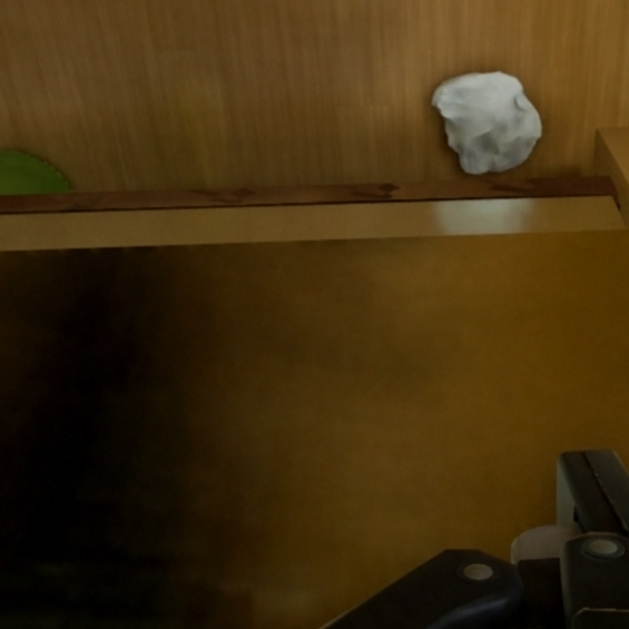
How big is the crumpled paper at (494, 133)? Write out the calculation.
Actual size: about 11.5 cm
Endpoints: (470, 73), (509, 167)
Size in pixels = sqrt((509 - 470)^2 + (167 - 73)^2) = 102 px
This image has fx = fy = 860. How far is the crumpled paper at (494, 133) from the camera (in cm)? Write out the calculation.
Distance from the camera = focal length * actual size / size in pixels = 860 * 11.5 / 102 = 97.0 cm
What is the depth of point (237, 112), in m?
0.952
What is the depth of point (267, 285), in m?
0.263
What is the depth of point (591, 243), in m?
0.275
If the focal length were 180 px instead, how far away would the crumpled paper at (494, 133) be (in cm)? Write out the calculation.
Distance from the camera = focal length * actual size / size in pixels = 180 * 11.5 / 102 = 20.3 cm
